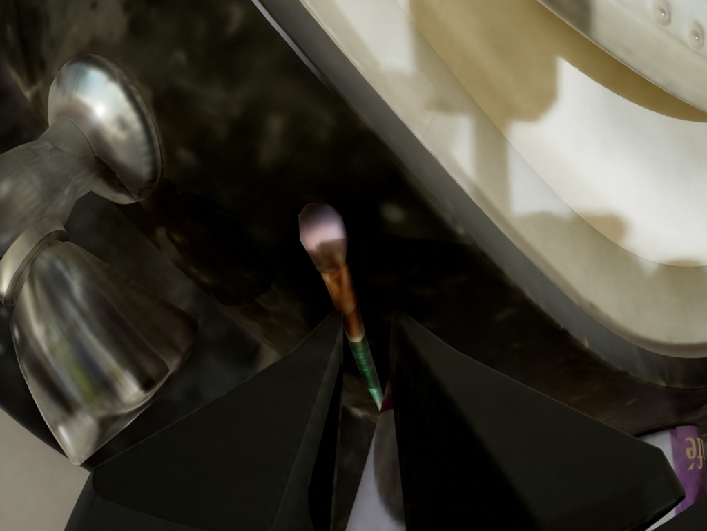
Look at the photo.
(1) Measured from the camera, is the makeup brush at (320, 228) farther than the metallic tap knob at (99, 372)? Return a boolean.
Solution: true
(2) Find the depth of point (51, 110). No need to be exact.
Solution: 6 cm
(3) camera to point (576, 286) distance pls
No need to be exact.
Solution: 11 cm
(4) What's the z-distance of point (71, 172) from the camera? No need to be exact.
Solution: 6 cm
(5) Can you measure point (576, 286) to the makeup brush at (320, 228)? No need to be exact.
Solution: 10 cm
